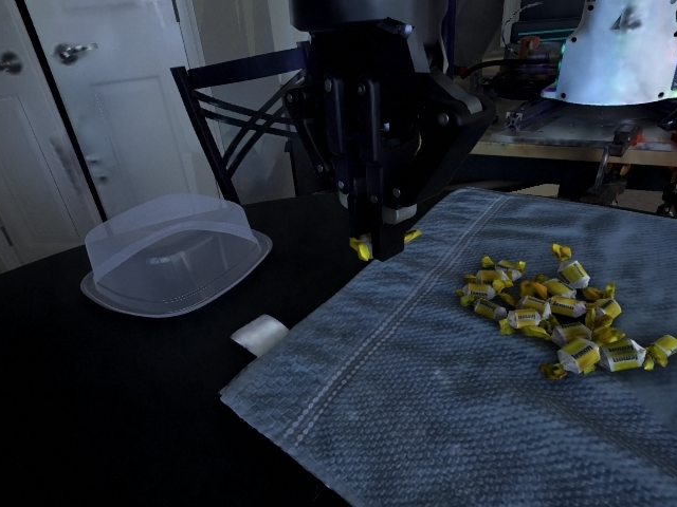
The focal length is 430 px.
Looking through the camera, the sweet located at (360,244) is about 0.249m away.
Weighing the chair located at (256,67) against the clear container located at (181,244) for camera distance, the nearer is the clear container.
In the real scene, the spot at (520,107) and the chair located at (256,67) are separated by 0.781m, point to point.
